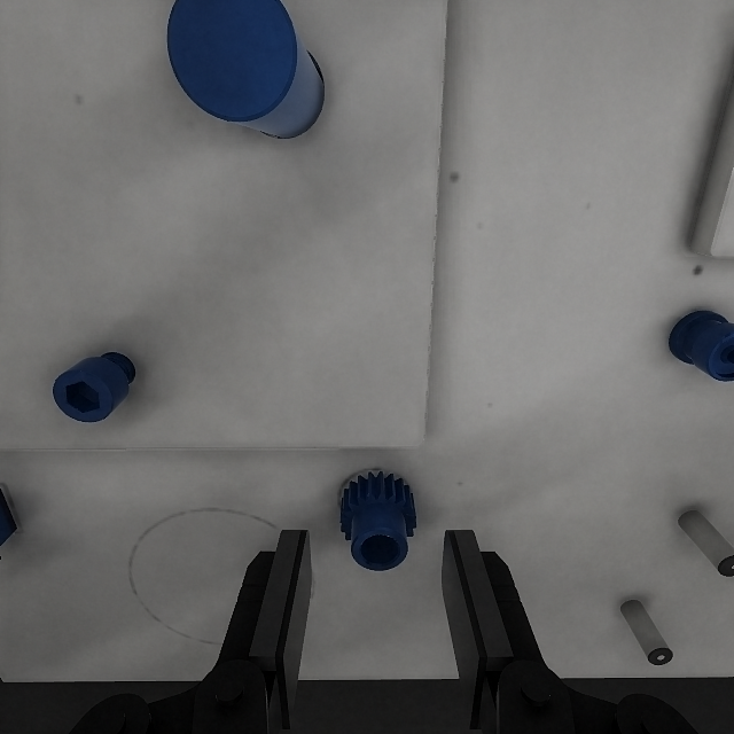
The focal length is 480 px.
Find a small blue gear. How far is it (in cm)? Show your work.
Pixel: (382, 539)
Opposite edges: (377, 474), (377, 570)
Span in pixels = 570 - 474 = 96 px
Actual span ≈ 2.6 cm
Distance from the camera = focal length × actual span / span in pixels = 480 × 2.6 / 96 = 13.0 cm
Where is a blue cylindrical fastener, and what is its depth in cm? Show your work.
Pixel: (95, 400)
Opposite edges: (65, 414), (124, 355)
Span in pixels = √((124 - 65)² + (414 - 355)²) = 83 px
Actual span ≈ 1.9 cm
Distance from the camera = focal length × actual span / span in pixels = 480 × 1.9 / 83 = 11.0 cm
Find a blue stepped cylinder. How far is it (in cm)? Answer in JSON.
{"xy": [711, 330], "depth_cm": 11.5}
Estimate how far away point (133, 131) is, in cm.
9.5
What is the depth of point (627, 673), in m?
0.181
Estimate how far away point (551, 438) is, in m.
0.140
